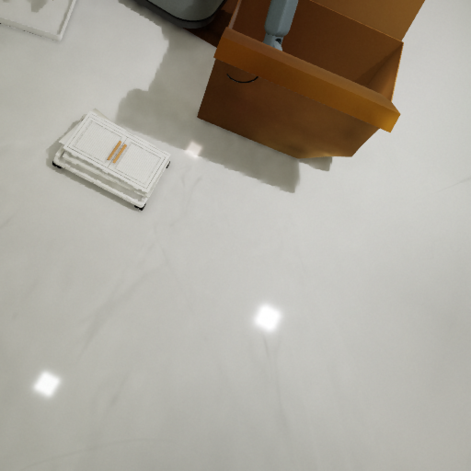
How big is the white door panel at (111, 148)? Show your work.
Actual size ≈ 36.4 cm
Edges: (75, 129), (159, 174)
Apparent size = sqrt((159 - 75)^2 + (174 - 129)^2) = 95 px
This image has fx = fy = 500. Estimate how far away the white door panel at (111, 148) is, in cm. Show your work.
Distance from the camera = focal length * actual size / apparent size = 500 * 36.4 / 95 = 191.6 cm
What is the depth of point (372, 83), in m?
2.275
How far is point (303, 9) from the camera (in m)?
2.073
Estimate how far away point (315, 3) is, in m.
2.029
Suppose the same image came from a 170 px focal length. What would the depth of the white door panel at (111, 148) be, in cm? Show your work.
Distance from the camera = focal length * actual size / apparent size = 170 * 36.4 / 95 = 65.1 cm
